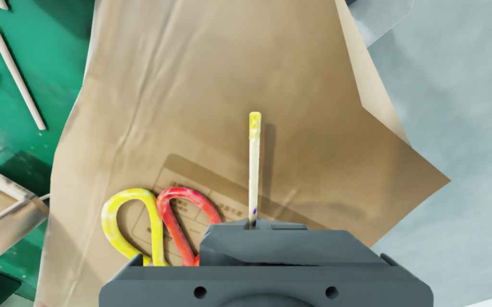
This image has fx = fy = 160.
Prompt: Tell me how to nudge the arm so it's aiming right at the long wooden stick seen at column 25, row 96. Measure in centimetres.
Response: left 22.6; up 12.4

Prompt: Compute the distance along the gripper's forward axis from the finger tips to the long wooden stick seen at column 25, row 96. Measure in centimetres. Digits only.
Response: 1.5

